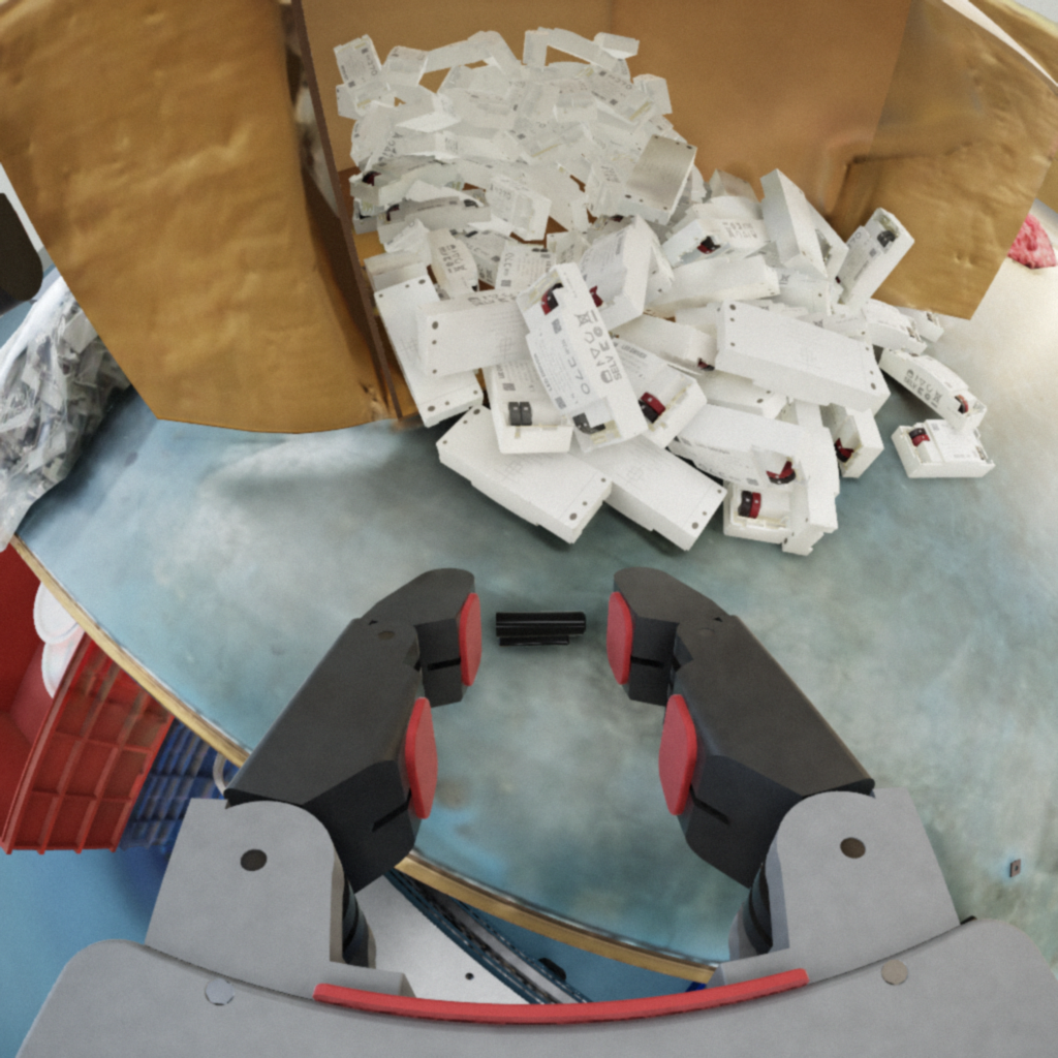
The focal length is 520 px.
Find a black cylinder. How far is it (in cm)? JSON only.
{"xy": [526, 622], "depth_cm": 24.7}
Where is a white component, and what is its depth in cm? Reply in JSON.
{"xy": [763, 457], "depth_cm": 23.3}
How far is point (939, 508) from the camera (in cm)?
29.1
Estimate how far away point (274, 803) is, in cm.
9.5
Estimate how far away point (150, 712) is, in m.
0.640
